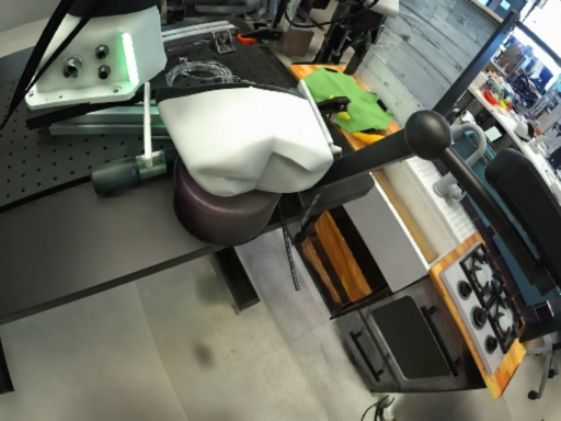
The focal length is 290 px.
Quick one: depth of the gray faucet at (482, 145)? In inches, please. That's 22.4in.
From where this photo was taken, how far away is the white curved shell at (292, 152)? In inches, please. Its depth is about 9.1in.
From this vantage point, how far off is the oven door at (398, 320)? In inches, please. Roughly 29.2in.
